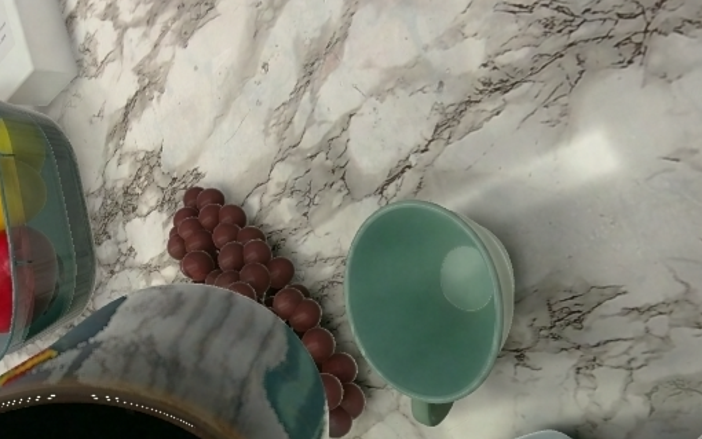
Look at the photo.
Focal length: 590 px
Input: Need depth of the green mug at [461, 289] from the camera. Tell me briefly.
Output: 32.6 cm from the camera.
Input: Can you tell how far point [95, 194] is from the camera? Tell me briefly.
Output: It's roughly 55.6 cm from the lens.
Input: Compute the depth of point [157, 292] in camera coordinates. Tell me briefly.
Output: 12.5 cm or so.
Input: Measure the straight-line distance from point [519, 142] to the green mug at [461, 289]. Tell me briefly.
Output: 8.6 cm
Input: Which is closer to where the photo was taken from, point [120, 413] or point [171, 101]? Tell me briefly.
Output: Point [120, 413], it seems.
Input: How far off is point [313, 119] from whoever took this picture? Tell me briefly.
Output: That's 38.4 cm.
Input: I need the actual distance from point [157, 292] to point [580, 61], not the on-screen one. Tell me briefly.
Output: Best guess: 23.5 cm.
